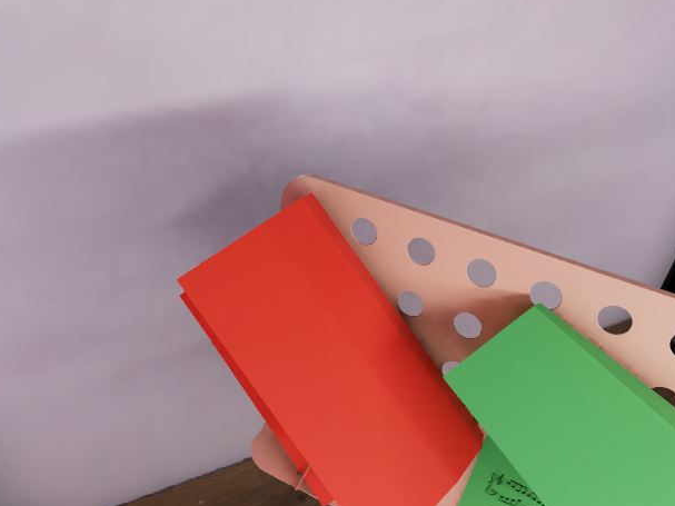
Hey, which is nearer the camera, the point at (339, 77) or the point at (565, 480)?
the point at (565, 480)
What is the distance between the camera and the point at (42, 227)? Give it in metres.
0.670 metres
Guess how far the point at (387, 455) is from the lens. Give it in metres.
0.414 metres
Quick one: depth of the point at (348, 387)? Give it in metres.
0.413 metres
